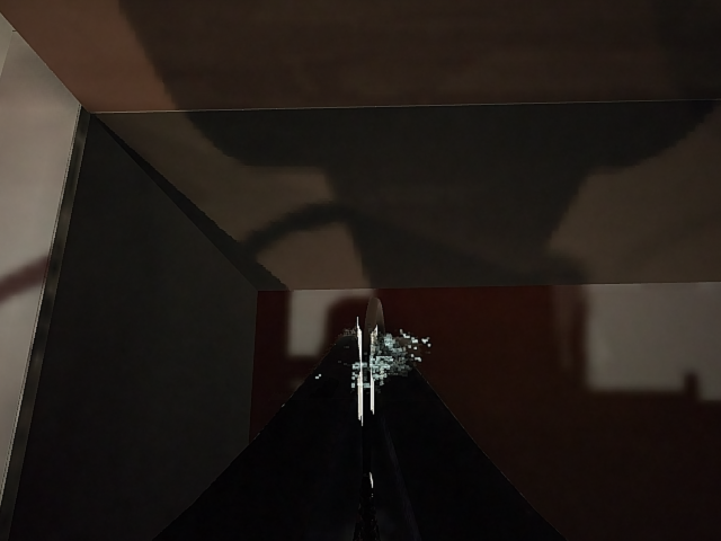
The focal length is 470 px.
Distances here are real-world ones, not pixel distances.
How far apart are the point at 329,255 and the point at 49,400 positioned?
85mm

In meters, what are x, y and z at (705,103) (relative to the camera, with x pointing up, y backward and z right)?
(0.027, -0.073, 0.055)

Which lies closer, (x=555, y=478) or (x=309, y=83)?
(x=309, y=83)

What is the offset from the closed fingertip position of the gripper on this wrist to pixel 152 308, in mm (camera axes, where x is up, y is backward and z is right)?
(10, -12, -43)

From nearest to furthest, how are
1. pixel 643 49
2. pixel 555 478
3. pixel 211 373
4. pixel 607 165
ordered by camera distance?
pixel 643 49 → pixel 607 165 → pixel 211 373 → pixel 555 478

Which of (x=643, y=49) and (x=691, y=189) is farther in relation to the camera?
(x=691, y=189)

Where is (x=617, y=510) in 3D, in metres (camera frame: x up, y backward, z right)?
(-0.078, -0.151, 0.084)

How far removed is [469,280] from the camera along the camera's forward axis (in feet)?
0.548

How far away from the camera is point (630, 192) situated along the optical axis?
102 millimetres

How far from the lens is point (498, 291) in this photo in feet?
0.573

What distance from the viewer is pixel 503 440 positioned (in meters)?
0.159

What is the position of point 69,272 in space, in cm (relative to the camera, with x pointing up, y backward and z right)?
(0.0, -7.0, -4.3)

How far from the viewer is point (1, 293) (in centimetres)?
6.4

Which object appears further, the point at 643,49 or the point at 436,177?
the point at 436,177

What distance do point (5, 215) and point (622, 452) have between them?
0.179 m

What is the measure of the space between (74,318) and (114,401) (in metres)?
0.018

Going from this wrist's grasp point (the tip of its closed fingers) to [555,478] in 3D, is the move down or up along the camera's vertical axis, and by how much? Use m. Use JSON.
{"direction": "down", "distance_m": 0.052}

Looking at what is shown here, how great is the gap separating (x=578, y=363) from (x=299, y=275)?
10.4 cm

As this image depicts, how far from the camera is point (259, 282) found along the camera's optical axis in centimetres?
16.7

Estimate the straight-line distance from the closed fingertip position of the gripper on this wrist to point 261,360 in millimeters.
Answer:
96

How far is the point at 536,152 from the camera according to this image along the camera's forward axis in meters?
0.087

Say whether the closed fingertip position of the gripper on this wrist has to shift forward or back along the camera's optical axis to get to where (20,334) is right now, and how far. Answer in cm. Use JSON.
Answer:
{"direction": "back", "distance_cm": 2.0}

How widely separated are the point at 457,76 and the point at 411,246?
0.070m

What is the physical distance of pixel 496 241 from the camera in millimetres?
131

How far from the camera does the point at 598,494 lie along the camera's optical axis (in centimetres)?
15.3

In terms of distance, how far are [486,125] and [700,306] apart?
144 mm

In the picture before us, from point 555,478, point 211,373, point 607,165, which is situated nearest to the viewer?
point 607,165
